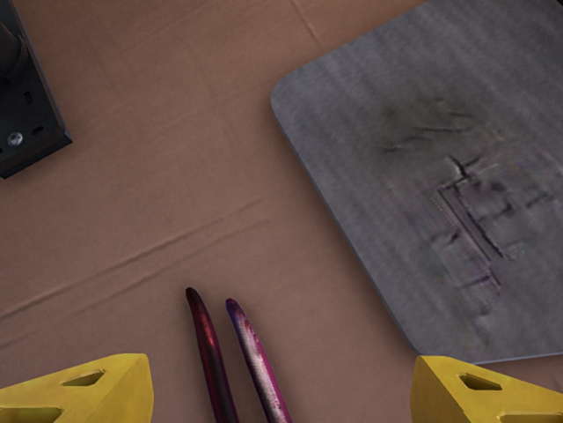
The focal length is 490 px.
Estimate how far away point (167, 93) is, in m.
0.411
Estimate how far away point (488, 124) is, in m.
0.336
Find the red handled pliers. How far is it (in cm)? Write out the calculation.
Pixel: (222, 392)
Opposite edges: (200, 358), (221, 353)
Apparent size = sqrt((221 - 200)^2 + (358 - 353)^2) = 22 px
Real size: about 1.3 cm
Distance from the camera = focal length * real size / apparent size = 490 * 1.3 / 22 = 29.0 cm
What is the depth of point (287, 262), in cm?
33.7
